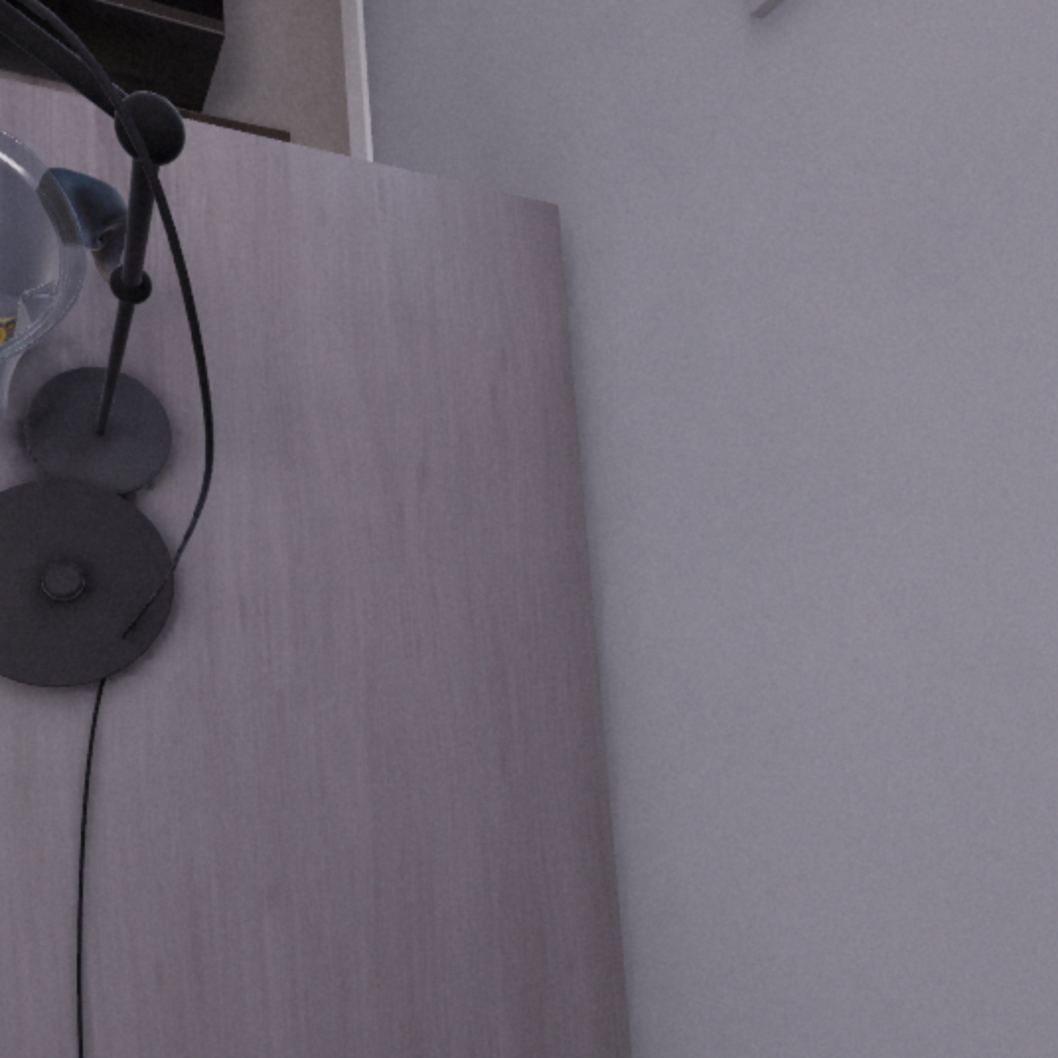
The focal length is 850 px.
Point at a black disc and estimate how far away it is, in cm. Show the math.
Pixel: (70, 583)
Opposite edges: (56, 480), (56, 686)
Size in pixels = 686 - 480 = 206 px
True size: about 17.4 cm
Depth = focal length * true size / size in pixels = 850 * 17.4 / 206 = 71.8 cm
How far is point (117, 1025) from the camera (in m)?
0.717
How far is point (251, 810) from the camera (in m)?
0.787
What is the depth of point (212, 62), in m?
1.436
